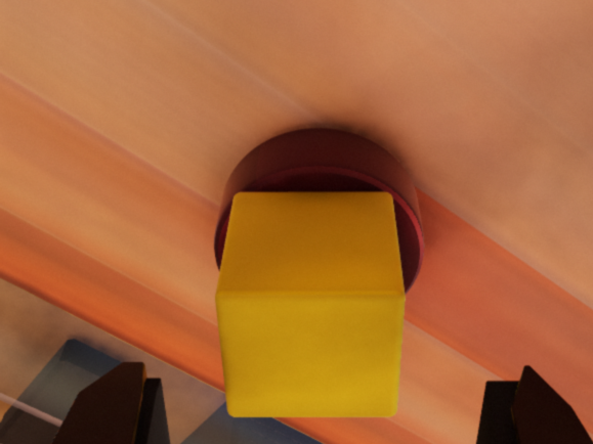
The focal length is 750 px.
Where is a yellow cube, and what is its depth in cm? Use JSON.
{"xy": [337, 252], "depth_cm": 12.5}
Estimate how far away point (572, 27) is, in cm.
14.2
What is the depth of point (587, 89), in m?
0.149
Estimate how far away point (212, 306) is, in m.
0.180
